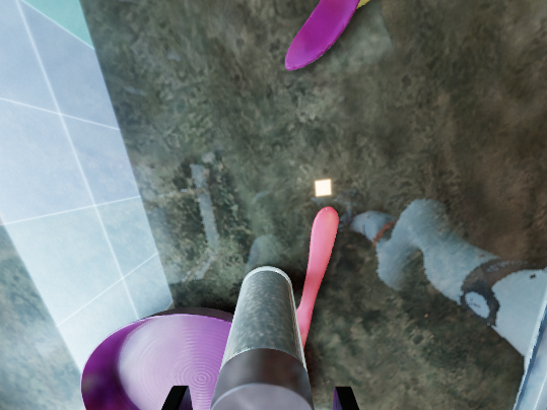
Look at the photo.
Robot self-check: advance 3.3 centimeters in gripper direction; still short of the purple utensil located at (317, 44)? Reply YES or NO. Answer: YES
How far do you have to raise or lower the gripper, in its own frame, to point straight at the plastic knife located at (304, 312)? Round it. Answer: down: 2 centimeters
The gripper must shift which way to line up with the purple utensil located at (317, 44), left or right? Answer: right
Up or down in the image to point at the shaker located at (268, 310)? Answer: up
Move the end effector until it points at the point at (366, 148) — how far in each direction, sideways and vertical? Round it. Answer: right: 7 centimeters / up: 11 centimeters
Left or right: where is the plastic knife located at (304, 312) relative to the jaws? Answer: right
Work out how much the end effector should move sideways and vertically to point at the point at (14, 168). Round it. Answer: left: 18 centimeters / up: 10 centimeters
